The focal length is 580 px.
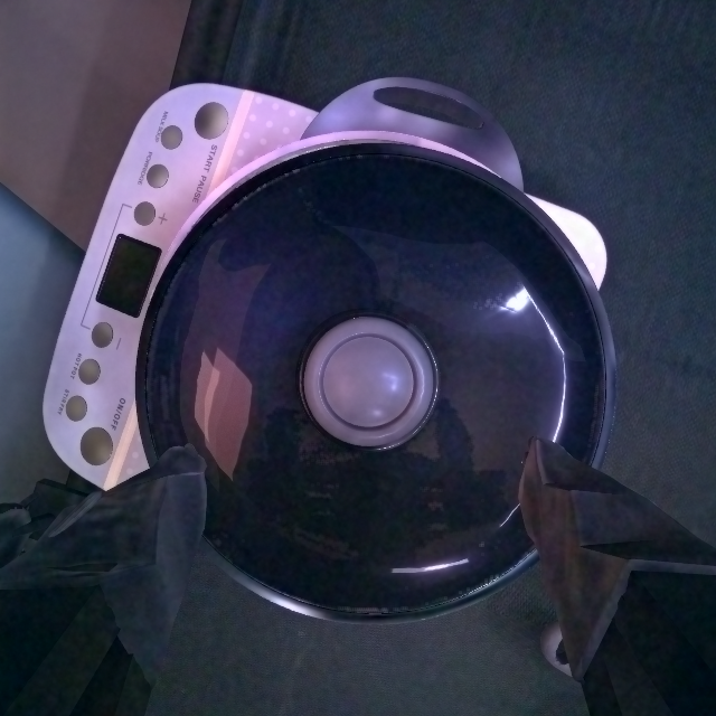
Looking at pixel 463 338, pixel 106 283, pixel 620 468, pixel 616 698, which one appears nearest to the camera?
pixel 616 698

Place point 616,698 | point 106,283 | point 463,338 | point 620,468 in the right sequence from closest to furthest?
point 616,698 → point 463,338 → point 106,283 → point 620,468

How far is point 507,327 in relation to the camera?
0.134 m

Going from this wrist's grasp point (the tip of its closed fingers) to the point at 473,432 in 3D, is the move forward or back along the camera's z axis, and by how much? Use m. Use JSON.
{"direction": "forward", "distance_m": 0.044}

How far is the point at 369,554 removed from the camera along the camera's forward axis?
0.135 metres

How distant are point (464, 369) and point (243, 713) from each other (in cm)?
20.7

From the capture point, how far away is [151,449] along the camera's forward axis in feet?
0.471

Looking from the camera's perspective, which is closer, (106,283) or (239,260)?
(239,260)

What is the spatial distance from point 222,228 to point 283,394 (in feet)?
0.140

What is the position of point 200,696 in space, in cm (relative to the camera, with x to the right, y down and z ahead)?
(-6.9, 14.8, 25.2)

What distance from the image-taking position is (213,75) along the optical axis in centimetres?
23.4

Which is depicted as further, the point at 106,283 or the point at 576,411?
the point at 106,283

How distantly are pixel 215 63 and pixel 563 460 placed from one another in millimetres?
221

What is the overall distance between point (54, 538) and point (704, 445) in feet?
0.841

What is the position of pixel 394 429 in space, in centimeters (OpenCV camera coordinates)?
(0.7, 1.5, 11.8)

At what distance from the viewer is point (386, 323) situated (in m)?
0.119

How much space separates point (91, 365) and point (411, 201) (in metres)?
0.142

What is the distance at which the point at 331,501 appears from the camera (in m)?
0.135

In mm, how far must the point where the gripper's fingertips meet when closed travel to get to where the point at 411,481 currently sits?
48

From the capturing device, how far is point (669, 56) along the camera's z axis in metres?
0.233

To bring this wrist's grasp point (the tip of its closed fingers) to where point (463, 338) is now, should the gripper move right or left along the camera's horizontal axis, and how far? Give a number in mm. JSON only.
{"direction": "right", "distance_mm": 23}

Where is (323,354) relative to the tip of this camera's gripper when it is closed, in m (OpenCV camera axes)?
(-0.008, -0.015, 0.029)

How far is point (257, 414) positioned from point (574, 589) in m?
0.083

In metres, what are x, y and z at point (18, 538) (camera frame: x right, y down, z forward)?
(-0.135, 0.072, 0.229)

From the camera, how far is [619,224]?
238 mm

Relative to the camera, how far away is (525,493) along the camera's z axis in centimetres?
8.5

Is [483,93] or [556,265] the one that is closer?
[556,265]
